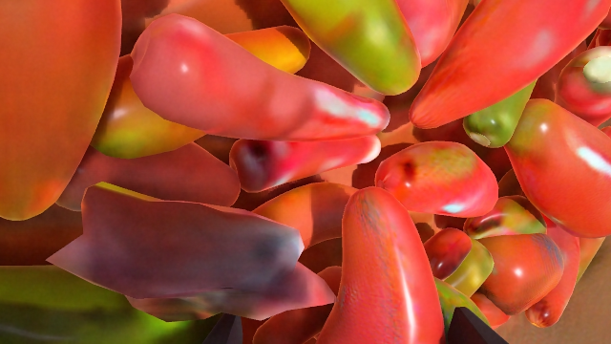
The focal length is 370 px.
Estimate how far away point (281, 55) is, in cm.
11.2
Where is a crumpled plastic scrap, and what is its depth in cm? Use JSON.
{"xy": [164, 271], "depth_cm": 7.2}
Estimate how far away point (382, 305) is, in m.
0.097
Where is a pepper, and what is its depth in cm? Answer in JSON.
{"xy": [422, 182], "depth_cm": 14.8}
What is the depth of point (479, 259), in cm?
16.4
